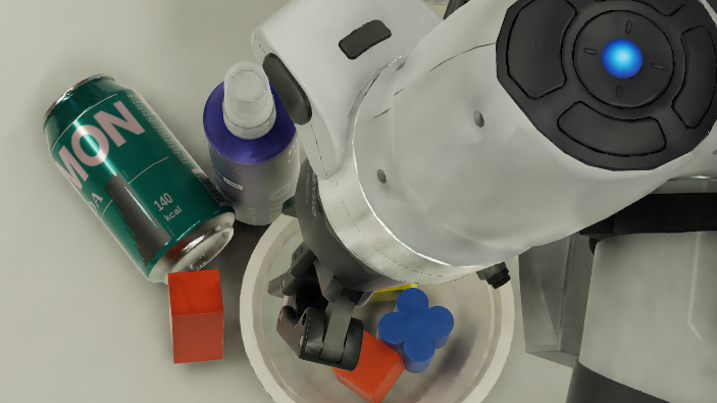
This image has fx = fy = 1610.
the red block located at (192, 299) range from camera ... 89.6 centimetres
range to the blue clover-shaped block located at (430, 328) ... 91.2 centimetres
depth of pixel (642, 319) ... 54.0 centimetres
